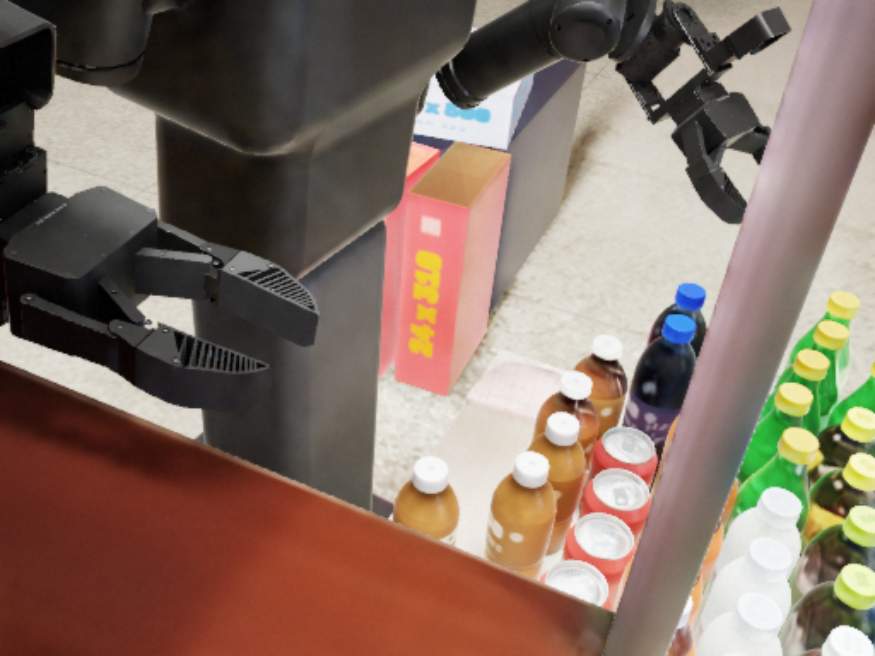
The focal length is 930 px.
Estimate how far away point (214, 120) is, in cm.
65.8
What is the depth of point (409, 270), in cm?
184.4
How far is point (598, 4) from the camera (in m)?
0.95
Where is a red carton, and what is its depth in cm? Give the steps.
Position in the image: (460, 298)
Edges: (428, 390), (463, 143)
Size in pixels = √((463 - 428)² + (390 - 143)²) = 249 px
Physical size ≈ 52.7 cm
Depth = focal length · physical size / size in pixels = 930 · 52.7 / 249 = 196.8 cm
